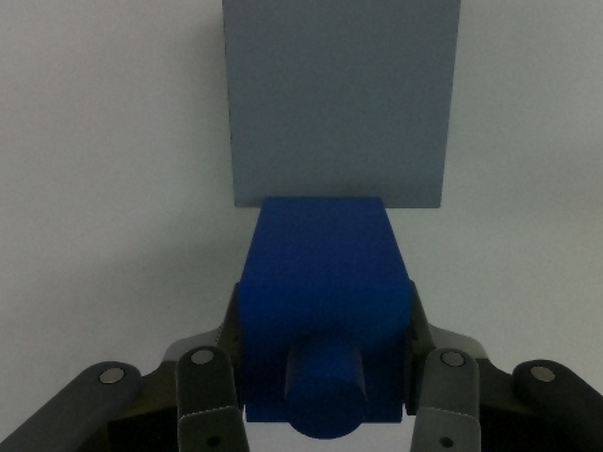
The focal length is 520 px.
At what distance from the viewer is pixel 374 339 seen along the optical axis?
0.445 feet

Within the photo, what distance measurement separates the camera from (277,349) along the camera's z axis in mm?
138

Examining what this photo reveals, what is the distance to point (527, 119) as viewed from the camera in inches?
11.35

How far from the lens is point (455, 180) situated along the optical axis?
30.3cm

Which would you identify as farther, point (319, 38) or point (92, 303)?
point (92, 303)

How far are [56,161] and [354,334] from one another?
0.242 metres

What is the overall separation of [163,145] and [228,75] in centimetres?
10.9

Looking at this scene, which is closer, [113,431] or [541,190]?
[113,431]

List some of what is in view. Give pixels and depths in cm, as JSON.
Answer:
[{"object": "blue block", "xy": [301, 251], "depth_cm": 15.0}]

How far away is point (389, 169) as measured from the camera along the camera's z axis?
218 mm

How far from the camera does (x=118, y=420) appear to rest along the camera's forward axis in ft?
0.363

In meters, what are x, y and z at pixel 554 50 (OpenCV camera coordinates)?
(0.136, -0.094, 0.274)

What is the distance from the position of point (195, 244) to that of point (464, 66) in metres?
0.188

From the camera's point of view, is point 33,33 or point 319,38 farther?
point 33,33

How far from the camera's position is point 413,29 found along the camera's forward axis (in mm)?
197

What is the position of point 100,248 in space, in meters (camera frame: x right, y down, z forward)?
(-0.125, 0.014, 0.328)

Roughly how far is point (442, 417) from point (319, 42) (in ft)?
0.495

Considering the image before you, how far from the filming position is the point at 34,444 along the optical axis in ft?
0.315
